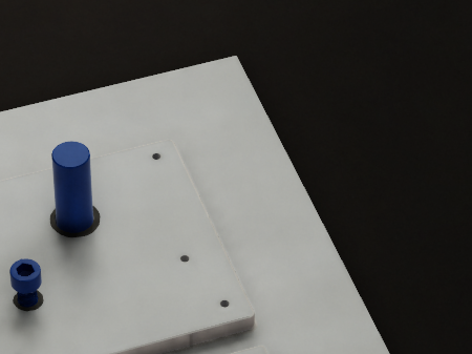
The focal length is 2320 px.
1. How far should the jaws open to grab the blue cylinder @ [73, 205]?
approx. 1.6 cm
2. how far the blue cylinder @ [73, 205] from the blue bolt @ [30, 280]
approx. 4.7 cm
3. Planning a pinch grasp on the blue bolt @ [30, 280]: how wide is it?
approx. 1.3 cm
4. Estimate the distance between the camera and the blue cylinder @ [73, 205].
approx. 98.4 cm
